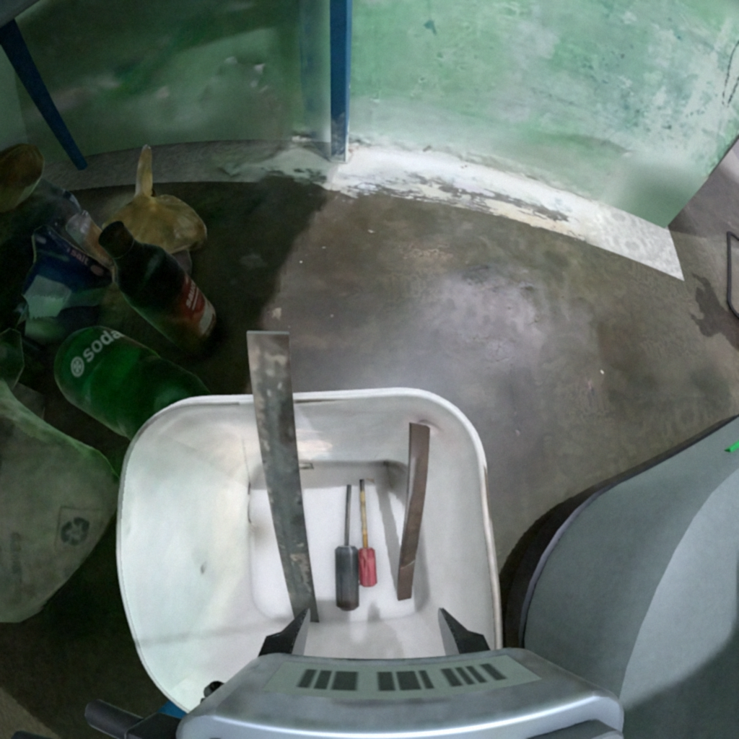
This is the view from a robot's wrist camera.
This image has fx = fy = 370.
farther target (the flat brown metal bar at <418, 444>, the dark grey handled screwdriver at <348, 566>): the dark grey handled screwdriver
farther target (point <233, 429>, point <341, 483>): point <341, 483>
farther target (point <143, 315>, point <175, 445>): point <143, 315>
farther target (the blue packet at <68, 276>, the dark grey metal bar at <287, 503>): the blue packet
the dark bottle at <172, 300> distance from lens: 35 cm
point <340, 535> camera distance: 40 cm
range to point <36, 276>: 33 cm
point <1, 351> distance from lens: 31 cm
